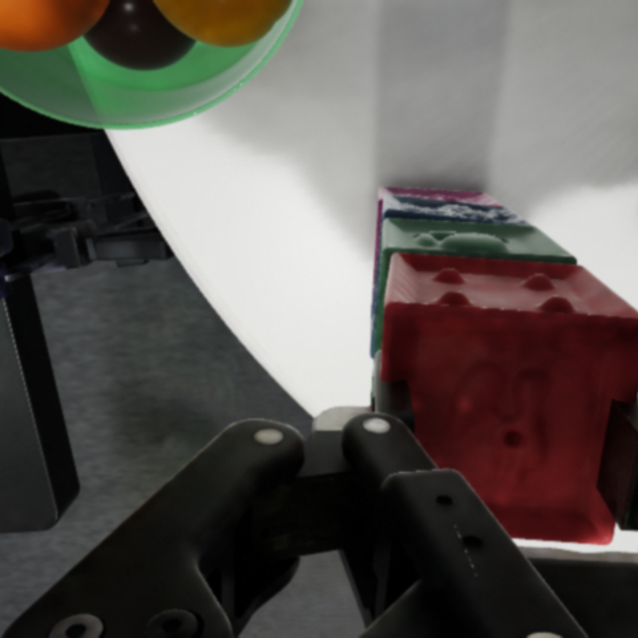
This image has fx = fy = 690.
Is the blue cube near (398, 204) within a radius of 20 cm around the gripper fingertips?
a) No b) Yes
b) Yes
Is the green cube near (444, 237) within a radius of 3.2 cm around the gripper fingertips?
a) Yes b) No
b) No
